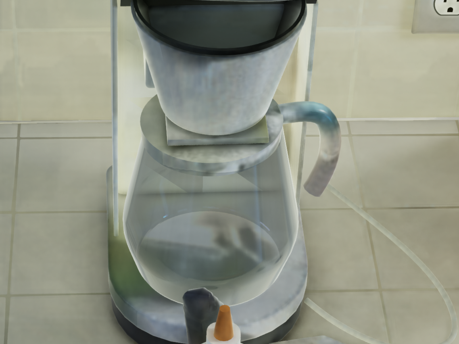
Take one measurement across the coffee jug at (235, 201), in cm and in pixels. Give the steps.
Real size ≈ 14.1 cm
Edge pixels: (127, 193), (297, 206)
Size in the image = √((297 - 127)² + (206 - 193)²) = 170 px
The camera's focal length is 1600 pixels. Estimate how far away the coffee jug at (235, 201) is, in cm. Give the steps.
Depth = focal length × real size / size in the image = 1600 × 14.1 / 170 = 132.7 cm
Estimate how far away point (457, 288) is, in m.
1.439
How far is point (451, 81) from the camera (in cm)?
159.8
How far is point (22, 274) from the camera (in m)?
1.426
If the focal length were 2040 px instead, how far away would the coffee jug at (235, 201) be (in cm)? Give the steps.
Depth = focal length × real size / size in the image = 2040 × 14.1 / 170 = 169.2 cm
